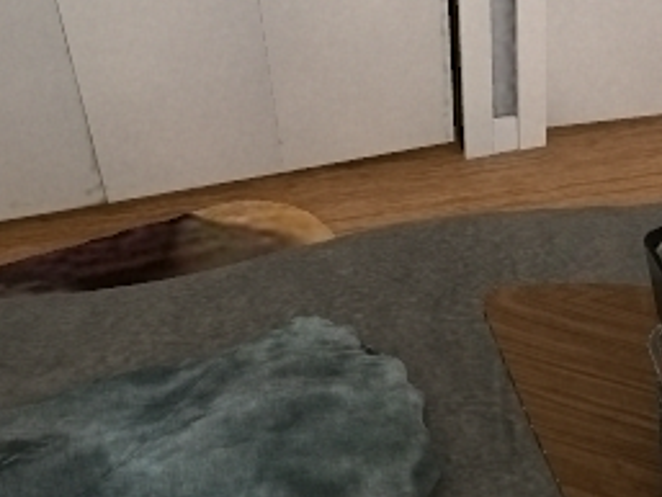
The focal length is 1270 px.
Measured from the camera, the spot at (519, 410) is 141 cm away.
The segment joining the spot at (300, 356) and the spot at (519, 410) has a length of 26 cm.
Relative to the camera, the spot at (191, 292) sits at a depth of 166 cm.
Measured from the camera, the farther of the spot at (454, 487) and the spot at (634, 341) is the spot at (454, 487).
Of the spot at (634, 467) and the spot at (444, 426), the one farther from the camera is the spot at (444, 426).
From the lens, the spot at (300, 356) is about 145 cm away.
